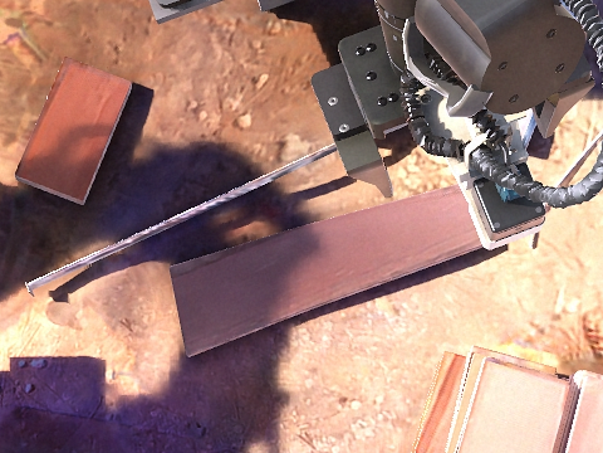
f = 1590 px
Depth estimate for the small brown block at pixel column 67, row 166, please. About 1.34 m
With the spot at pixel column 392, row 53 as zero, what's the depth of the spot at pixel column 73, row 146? About 0.52 m
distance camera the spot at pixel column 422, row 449 About 1.27 m
